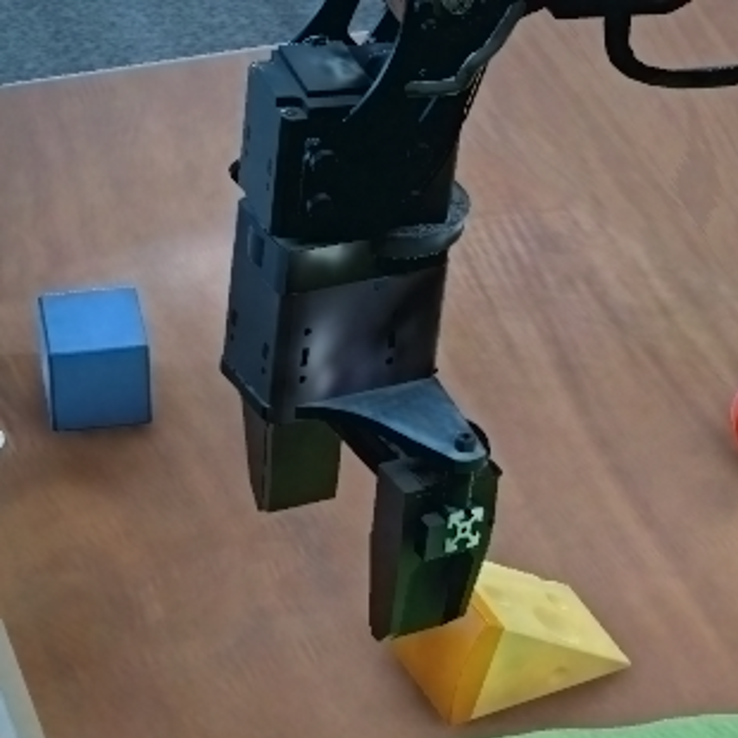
Teleop here, how wide is the blue cube so I can set the jaws, in cm? Digits only.
3.0
what is distance of the yellow block at pixel <496, 658> to the camera
Use cm. Digits only.
100.0
